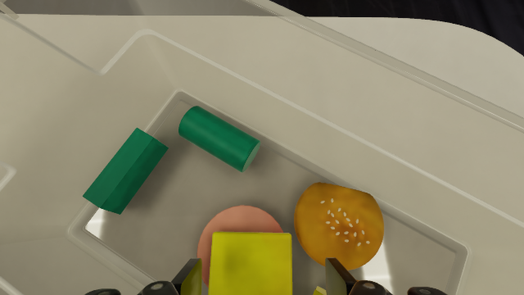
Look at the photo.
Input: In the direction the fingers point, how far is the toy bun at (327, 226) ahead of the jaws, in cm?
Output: 1.9 centimeters
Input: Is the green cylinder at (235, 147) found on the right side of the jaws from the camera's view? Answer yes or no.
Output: no
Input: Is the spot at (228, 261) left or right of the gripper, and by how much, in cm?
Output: 2.4 centimeters left
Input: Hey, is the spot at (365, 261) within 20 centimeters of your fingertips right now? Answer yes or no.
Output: yes
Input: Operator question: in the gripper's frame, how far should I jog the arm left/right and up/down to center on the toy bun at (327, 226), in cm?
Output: 4.6 centimeters right, then 2.2 centimeters up
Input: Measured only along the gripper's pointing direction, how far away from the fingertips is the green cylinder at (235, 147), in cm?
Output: 2.0 centimeters
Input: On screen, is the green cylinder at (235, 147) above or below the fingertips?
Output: above
